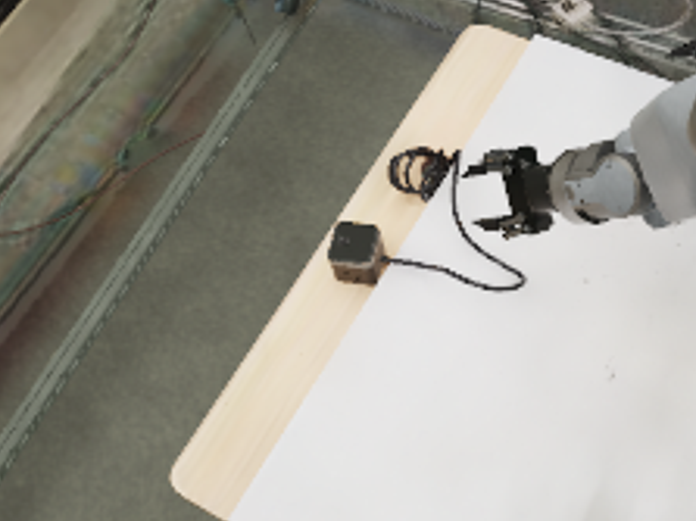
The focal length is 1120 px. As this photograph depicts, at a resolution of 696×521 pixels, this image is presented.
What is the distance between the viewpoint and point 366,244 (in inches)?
55.58

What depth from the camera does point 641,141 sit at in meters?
0.882

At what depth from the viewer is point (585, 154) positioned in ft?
3.440

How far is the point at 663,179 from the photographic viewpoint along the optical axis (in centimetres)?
85.6

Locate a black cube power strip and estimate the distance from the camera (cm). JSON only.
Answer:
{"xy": [363, 244], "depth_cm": 141.2}

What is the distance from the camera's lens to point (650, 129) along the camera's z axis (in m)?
0.840

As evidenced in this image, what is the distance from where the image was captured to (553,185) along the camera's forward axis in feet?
3.522
